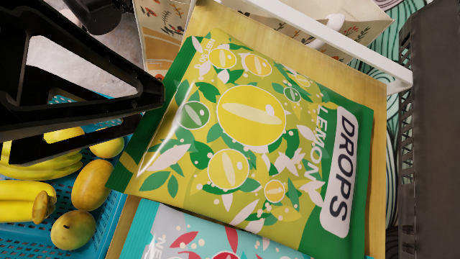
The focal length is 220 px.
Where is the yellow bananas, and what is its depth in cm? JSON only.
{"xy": [37, 203], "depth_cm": 28.0}
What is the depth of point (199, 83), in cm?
13.8
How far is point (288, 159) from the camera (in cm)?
13.1
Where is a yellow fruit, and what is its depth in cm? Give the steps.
Pixel: (80, 229)
Edge pixels: (60, 217), (86, 243)
Size in pixels = sqrt((86 - 60)^2 + (243 - 217)^2) = 37 px
Actual size ≈ 5.5 cm
Depth = focal length * actual size / size in pixels = 220 * 5.5 / 37 = 32.7 cm
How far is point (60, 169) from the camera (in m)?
0.36
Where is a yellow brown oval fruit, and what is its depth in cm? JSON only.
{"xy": [83, 193], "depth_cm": 34.1}
